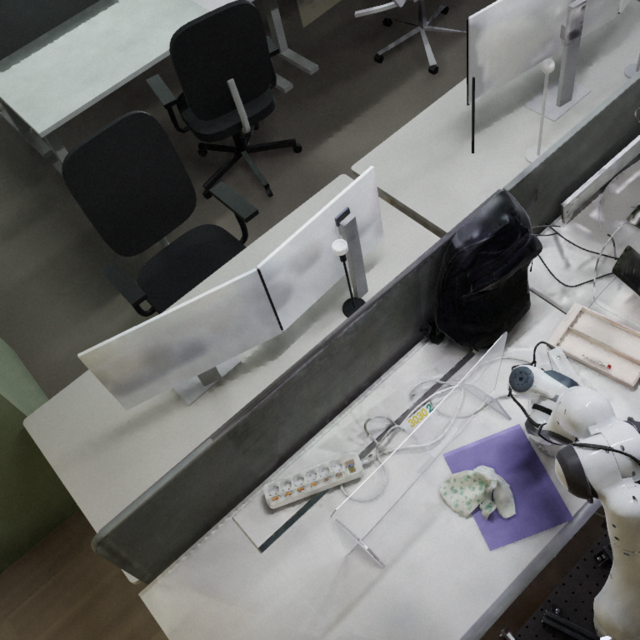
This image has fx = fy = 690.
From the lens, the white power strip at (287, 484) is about 214cm away.
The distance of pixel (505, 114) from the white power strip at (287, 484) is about 181cm.
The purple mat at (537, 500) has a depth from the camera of 200cm.
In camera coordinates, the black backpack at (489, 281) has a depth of 203cm.
